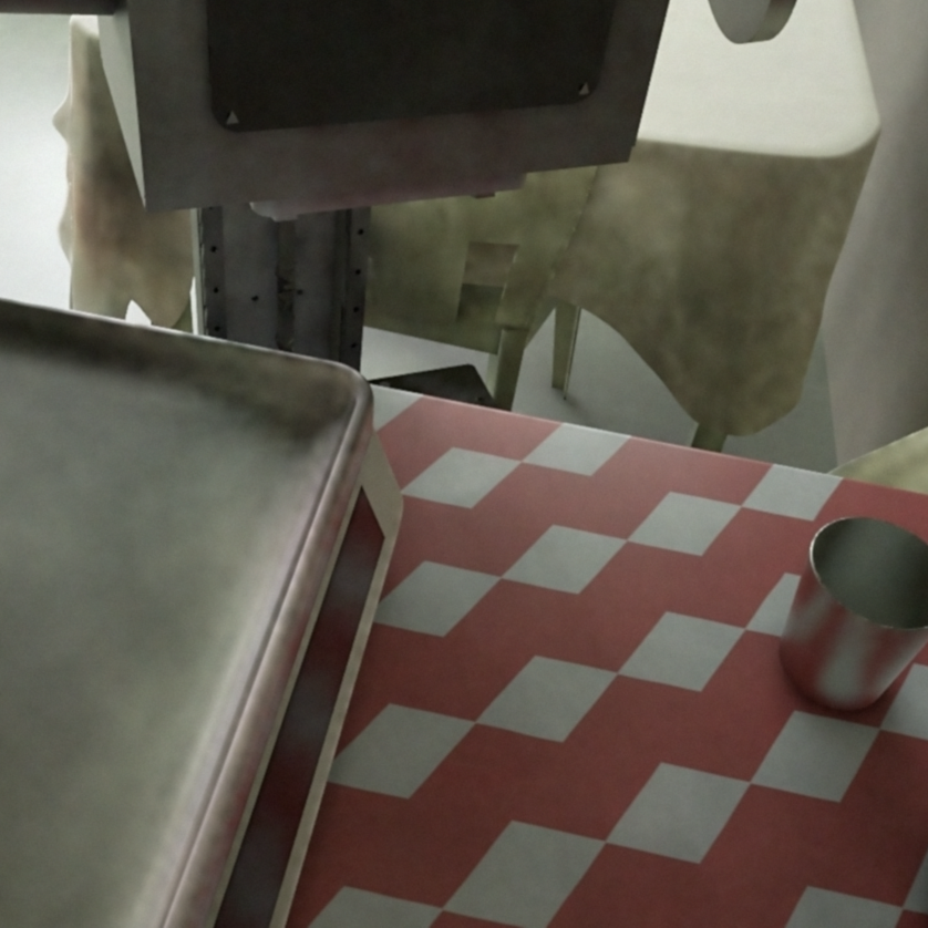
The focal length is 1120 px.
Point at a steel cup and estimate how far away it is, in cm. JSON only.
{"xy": [839, 599], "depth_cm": 58.2}
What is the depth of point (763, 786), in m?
0.520
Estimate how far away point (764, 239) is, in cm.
117.3
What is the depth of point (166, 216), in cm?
130.4
